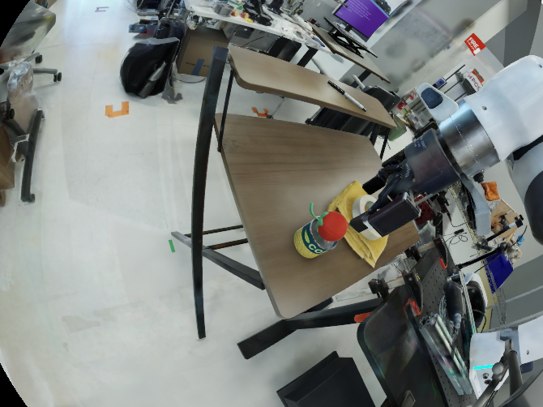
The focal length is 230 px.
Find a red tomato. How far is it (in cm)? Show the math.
Position in the image: (329, 229)
Endpoints: (317, 224), (342, 214)
Size in the image = √((342 − 317)² + (224 − 214)²) = 27 px
Real size ≈ 4.8 cm
Depth = focal length × real size ÷ size in the image = 230 × 4.8 ÷ 27 = 40.9 cm
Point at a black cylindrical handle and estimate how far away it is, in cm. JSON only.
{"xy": [459, 306], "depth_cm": 46.7}
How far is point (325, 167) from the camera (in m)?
0.612
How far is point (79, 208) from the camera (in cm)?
70.2
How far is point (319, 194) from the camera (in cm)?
54.6
